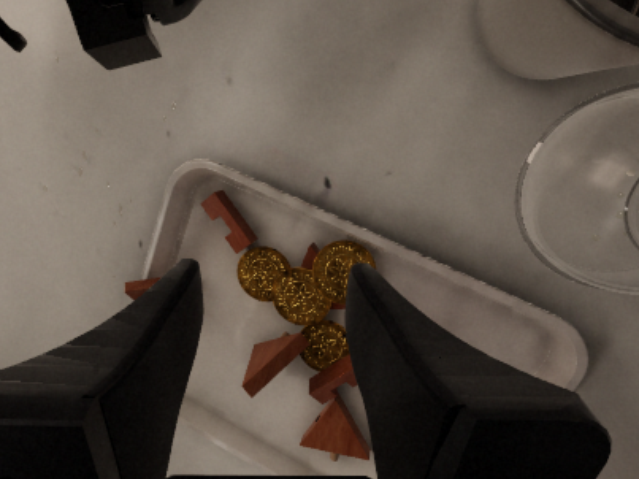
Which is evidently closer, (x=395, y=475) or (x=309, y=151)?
(x=395, y=475)

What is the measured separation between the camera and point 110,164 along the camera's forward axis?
0.804 feet

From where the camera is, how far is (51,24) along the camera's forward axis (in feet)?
0.76

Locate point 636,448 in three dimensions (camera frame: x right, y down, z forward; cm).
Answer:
(16.2, 10.8, 22.5)

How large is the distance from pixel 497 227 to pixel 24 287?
32.8cm

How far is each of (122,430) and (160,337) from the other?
0.02 meters

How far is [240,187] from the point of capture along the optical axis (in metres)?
0.23

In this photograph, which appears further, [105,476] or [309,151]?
[309,151]

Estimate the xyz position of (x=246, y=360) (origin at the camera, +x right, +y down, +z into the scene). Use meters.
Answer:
(-0.050, 0.079, 0.256)

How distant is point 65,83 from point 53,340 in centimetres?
19.2

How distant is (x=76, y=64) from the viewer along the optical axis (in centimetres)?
23.3

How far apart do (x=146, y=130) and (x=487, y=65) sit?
7.43 inches

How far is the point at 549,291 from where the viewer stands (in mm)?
215

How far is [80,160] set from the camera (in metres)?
0.25

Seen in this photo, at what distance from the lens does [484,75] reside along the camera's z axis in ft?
0.65

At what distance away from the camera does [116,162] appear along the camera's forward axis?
0.24 meters

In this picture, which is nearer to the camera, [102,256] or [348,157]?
[348,157]
